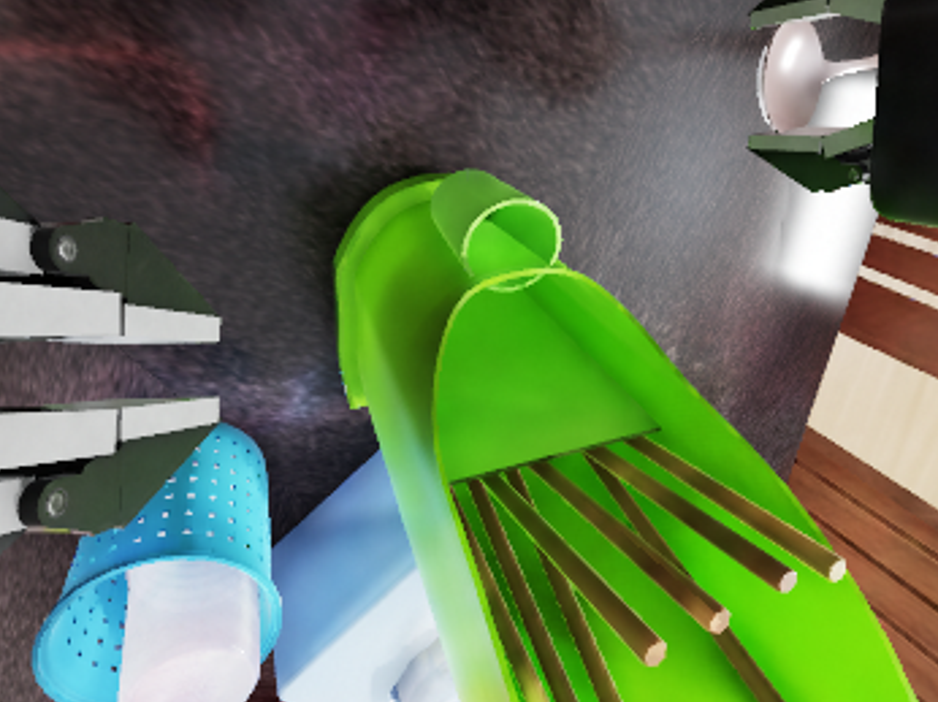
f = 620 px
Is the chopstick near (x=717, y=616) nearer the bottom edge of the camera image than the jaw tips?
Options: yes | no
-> yes
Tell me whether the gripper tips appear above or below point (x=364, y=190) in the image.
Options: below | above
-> below
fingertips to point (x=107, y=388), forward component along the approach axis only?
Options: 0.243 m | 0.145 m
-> 0.145 m
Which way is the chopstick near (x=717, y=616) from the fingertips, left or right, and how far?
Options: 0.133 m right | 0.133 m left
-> 0.133 m right
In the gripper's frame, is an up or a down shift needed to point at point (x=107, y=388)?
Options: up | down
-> down
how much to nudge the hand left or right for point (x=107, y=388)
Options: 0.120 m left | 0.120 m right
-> 0.120 m left
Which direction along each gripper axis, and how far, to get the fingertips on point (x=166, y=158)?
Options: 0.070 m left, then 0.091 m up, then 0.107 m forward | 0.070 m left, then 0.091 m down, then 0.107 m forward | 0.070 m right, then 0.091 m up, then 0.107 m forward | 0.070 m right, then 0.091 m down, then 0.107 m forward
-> 0.070 m left, then 0.091 m up, then 0.107 m forward
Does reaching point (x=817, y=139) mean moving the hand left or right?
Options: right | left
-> right
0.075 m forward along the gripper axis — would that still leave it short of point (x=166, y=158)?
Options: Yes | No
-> Yes
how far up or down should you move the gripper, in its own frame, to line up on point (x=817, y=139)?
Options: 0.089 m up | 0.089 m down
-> 0.089 m up
